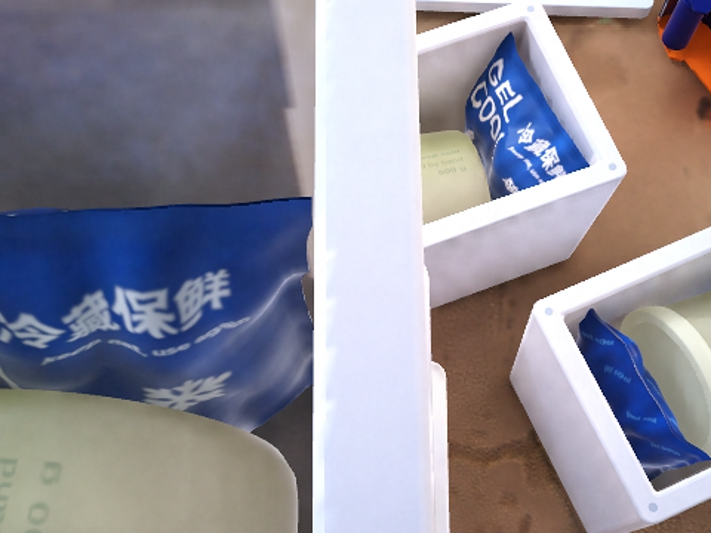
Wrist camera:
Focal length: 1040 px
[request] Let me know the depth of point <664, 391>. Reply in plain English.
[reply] In this image, the depth of point <664, 391> is roughly 68.8 centimetres.
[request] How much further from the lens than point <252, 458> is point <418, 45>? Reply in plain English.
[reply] Compared with point <252, 458>, point <418, 45> is farther from the lens by 49.6 centimetres.
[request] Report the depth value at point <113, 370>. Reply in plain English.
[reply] The photo places point <113, 370> at a depth of 19.9 centimetres.
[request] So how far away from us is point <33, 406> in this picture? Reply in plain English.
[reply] The z-distance from the camera to point <33, 406> is 18.1 centimetres.
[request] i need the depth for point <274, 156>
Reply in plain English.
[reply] The distance from the camera to point <274, 156> is 21.8 centimetres.
